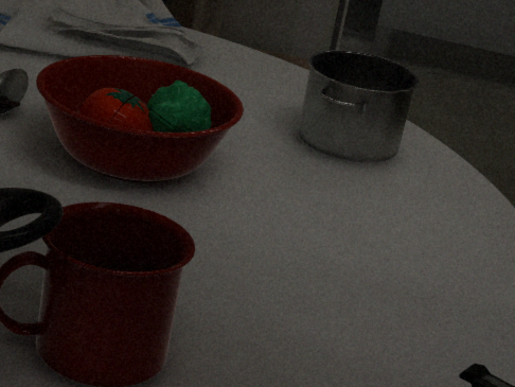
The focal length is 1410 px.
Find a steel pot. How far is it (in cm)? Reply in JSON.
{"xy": [360, 122], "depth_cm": 117.1}
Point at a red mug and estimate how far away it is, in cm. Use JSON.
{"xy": [120, 266], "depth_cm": 87.1}
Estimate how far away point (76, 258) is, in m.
0.86
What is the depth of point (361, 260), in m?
1.03
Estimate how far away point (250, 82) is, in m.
1.33
